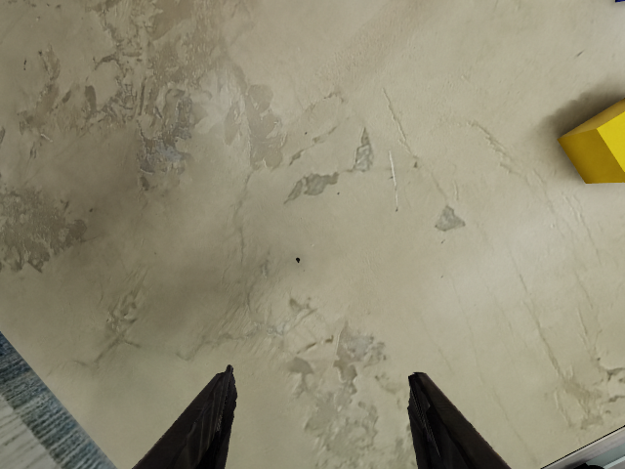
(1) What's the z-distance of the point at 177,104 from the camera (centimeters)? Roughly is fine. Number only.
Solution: 22
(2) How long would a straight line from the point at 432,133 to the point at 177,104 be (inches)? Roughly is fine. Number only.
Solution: 7
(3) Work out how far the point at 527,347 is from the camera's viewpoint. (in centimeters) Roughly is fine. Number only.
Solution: 20
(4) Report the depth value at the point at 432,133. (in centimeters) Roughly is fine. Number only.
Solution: 19
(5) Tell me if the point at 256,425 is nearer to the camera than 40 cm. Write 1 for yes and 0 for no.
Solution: 1
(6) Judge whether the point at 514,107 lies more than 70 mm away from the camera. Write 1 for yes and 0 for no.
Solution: 1
